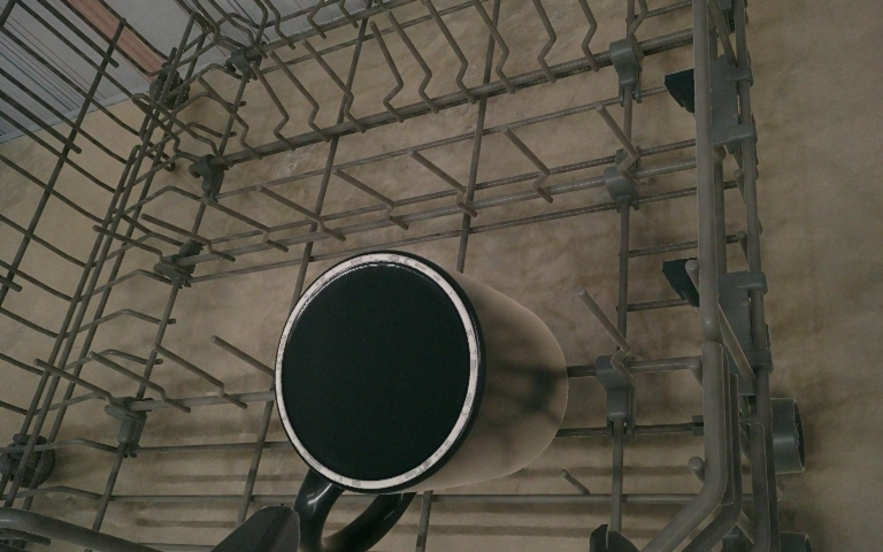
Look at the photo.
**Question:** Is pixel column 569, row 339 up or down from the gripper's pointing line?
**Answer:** down

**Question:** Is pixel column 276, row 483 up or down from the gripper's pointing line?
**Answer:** down

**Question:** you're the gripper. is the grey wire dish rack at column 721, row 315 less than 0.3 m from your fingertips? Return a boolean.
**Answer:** True

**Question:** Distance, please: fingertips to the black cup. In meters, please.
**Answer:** 0.173

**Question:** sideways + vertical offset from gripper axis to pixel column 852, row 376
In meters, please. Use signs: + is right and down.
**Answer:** [0.161, 0.112]

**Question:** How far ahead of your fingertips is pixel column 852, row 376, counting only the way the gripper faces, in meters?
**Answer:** 0.225

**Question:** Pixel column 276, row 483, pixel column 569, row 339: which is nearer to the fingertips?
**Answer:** pixel column 569, row 339

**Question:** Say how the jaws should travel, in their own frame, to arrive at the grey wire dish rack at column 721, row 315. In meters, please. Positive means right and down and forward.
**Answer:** [0.076, 0.043, 0.144]

